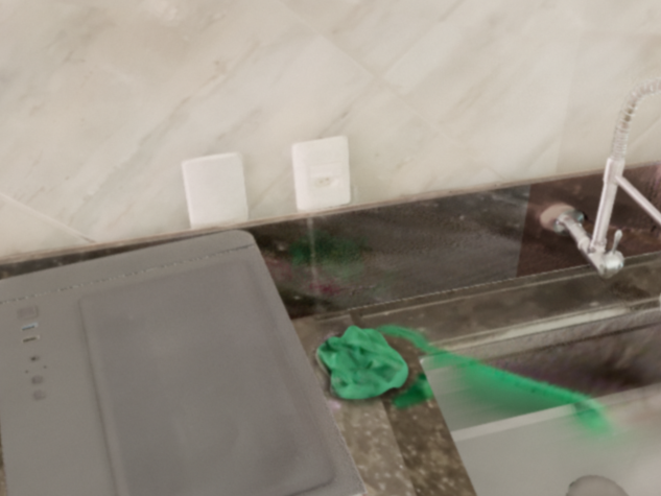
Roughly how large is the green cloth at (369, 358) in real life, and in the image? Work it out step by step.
Physical size ≈ 10.4 cm
Opposite edges: (329, 377), (392, 348)
Size in pixels = √((392 - 329)² + (377 - 348)²) = 69 px
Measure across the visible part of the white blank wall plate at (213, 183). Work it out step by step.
Physical size ≈ 8.1 cm
Opposite edges: (185, 195), (244, 186)
Size in pixels = √((244 - 185)² + (195 - 186)²) = 60 px
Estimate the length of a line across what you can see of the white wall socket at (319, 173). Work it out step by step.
Physical size ≈ 8.1 cm
Opposite edges: (293, 176), (348, 171)
Size in pixels = √((348 - 293)² + (176 - 171)²) = 55 px
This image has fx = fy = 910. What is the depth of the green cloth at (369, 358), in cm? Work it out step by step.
Depth = focal length · physical size / size in pixels = 910 · 10.4 / 69 = 137.2 cm
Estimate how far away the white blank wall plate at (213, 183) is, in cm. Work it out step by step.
Depth = focal length · physical size / size in pixels = 910 · 8.1 / 60 = 122.8 cm
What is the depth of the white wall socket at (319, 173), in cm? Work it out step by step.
Depth = focal length · physical size / size in pixels = 910 · 8.1 / 55 = 134.0 cm
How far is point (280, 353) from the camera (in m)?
0.892
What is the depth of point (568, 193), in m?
1.494
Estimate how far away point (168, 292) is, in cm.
95.1
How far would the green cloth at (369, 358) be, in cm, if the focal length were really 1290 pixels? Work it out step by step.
Depth = focal length · physical size / size in pixels = 1290 · 10.4 / 69 = 194.4 cm
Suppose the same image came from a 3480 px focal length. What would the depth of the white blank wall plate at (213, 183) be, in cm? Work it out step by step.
Depth = focal length · physical size / size in pixels = 3480 · 8.1 / 60 = 469.8 cm
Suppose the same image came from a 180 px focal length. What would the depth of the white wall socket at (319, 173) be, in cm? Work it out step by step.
Depth = focal length · physical size / size in pixels = 180 · 8.1 / 55 = 26.5 cm
